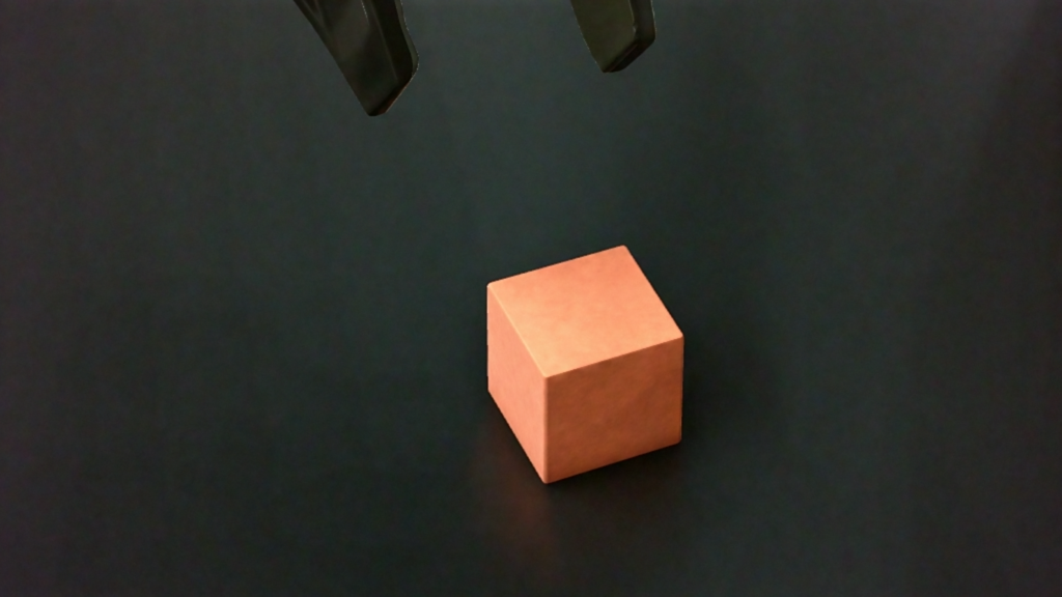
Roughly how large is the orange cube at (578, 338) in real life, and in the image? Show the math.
Real size ~ 4.8 cm
Edge pixels: (555, 264), (616, 462)
Size in the image = sqrt((616 - 555)**2 + (462 - 264)**2) = 207 px
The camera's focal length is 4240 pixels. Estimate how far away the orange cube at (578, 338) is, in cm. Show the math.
Distance = focal length * real size / size in the image = 4240 * 4.8 / 207 = 98.3 cm
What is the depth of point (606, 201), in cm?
105.8
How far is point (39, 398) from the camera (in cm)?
100.7
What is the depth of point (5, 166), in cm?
106.8
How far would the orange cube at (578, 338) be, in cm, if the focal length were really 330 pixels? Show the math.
Distance = focal length * real size / size in the image = 330 * 4.8 / 207 = 7.7 cm
